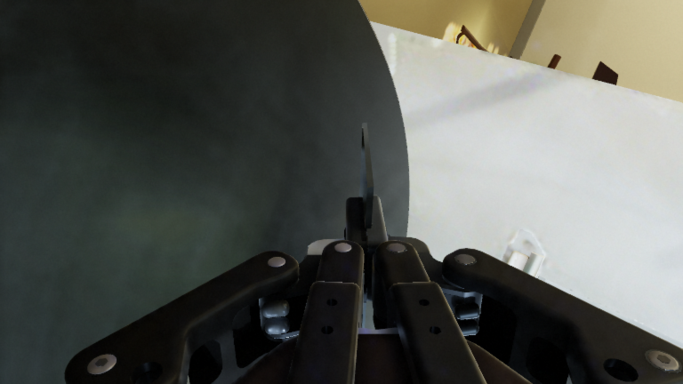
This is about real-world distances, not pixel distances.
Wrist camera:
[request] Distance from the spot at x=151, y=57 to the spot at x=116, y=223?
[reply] 71 mm
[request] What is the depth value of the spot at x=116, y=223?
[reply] 191 mm
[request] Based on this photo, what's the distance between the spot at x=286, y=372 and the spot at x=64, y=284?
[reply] 136 mm
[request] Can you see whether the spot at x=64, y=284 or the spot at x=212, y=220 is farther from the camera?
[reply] the spot at x=212, y=220
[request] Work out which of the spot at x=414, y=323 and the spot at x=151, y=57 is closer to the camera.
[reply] the spot at x=414, y=323
